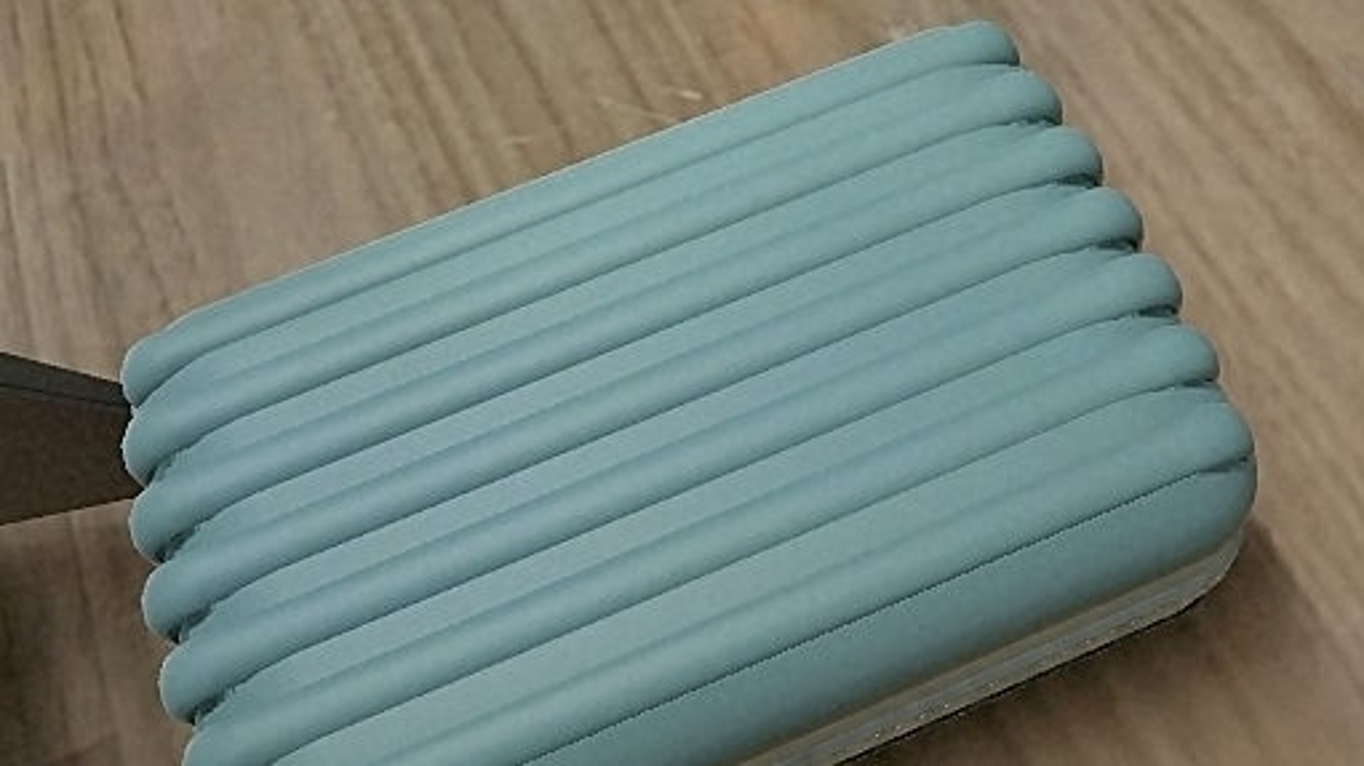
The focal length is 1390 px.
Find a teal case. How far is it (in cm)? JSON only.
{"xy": [561, 575], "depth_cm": 14.1}
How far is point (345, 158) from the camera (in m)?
0.22
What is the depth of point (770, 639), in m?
0.14
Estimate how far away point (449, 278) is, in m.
0.16
